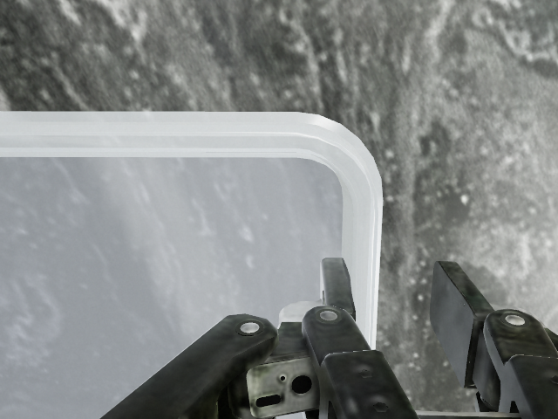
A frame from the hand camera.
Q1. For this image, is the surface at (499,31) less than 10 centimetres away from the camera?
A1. No

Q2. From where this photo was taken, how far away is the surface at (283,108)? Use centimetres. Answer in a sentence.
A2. Seen from the camera, the surface at (283,108) lies at a depth of 17.0 centimetres.

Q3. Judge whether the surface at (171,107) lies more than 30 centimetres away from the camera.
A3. No

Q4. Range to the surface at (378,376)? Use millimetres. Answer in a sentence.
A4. From the viewpoint of this photo, the surface at (378,376) is 94 millimetres away.

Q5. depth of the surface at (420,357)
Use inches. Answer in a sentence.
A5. In camera coordinates, the surface at (420,357) has a depth of 7.7 inches.

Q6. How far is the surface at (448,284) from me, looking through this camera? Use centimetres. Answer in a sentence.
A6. The camera is separated from the surface at (448,284) by 15.2 centimetres.

